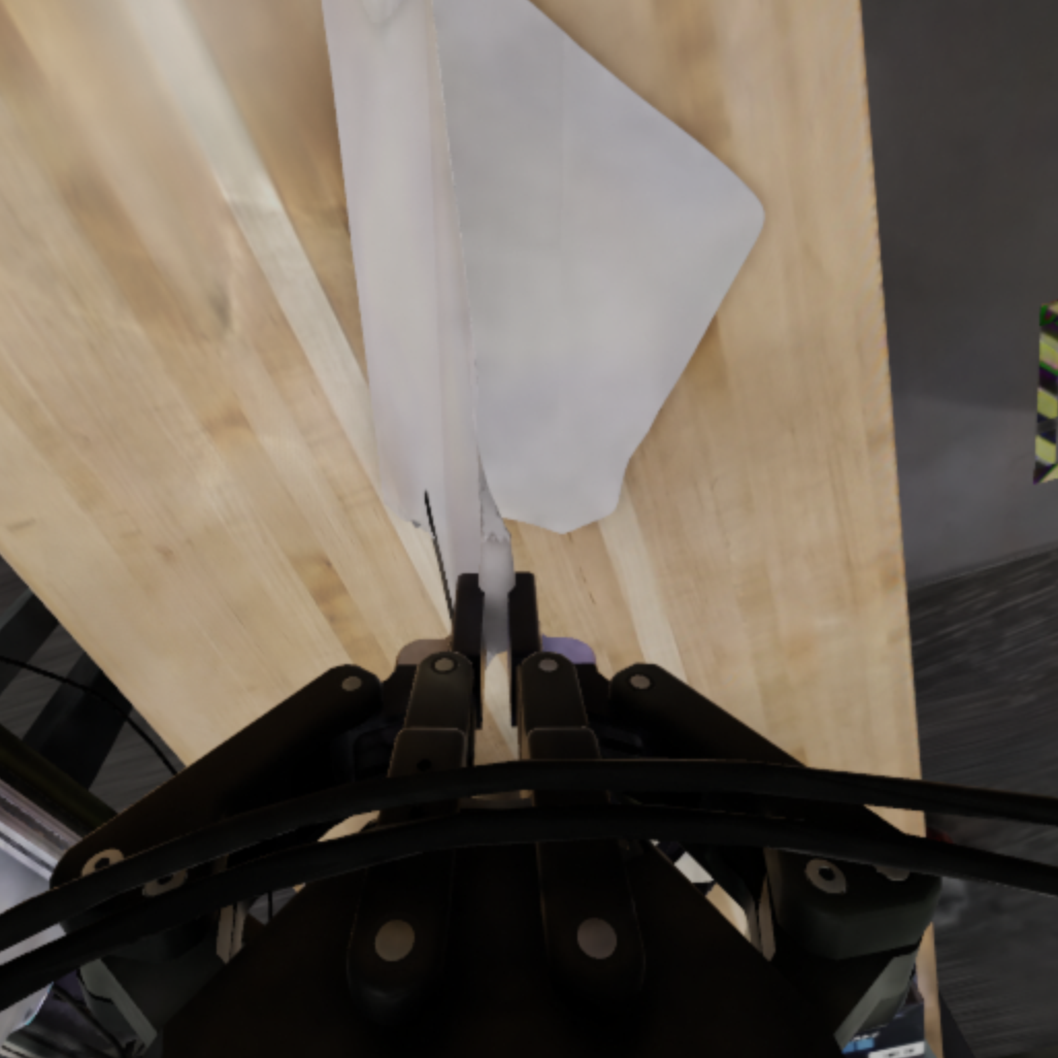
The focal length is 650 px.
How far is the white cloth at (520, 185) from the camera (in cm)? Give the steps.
Real span ≈ 19.5 cm
Opposite edges: (348, 208), (719, 160)
Span in pixels = √((719 - 348)² + (208 - 160)²) = 374 px
Distance from the camera = focal length · real span / span in pixels = 650 · 19.5 / 374 = 33.9 cm
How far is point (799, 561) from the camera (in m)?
0.473
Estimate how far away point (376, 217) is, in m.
0.295
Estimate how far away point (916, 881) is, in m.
0.091
